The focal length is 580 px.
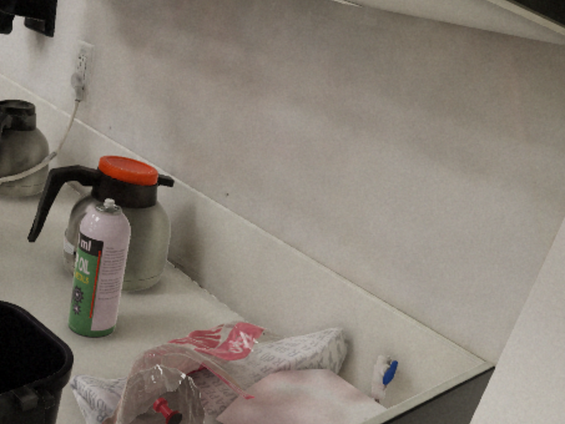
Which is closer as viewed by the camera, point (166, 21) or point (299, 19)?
point (299, 19)

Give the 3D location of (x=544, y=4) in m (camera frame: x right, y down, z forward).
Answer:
(0.164, -0.129, 0.389)

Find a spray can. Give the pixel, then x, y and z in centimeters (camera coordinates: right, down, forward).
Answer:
(106, 246), at (-21.7, 4.4, 70.3)

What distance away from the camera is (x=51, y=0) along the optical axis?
1276 millimetres

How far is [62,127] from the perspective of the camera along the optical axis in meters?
1.280

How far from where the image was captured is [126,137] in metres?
1.123

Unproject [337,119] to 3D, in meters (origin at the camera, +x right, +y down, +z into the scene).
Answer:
(0.070, -0.118, 0.773)

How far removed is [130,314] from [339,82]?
434 millimetres

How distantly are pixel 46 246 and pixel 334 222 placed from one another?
1.664ft

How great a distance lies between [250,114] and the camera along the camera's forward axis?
2.903 feet

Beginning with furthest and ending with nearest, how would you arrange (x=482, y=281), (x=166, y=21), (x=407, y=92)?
(x=166, y=21)
(x=407, y=92)
(x=482, y=281)

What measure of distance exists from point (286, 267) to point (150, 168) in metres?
0.271

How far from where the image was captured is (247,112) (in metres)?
0.888

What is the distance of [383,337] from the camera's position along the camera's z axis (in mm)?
723

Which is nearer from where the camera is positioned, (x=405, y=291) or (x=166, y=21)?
(x=405, y=291)

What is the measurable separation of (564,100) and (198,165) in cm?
56.6

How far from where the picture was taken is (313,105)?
0.800 m

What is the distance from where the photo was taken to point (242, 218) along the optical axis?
0.898 meters
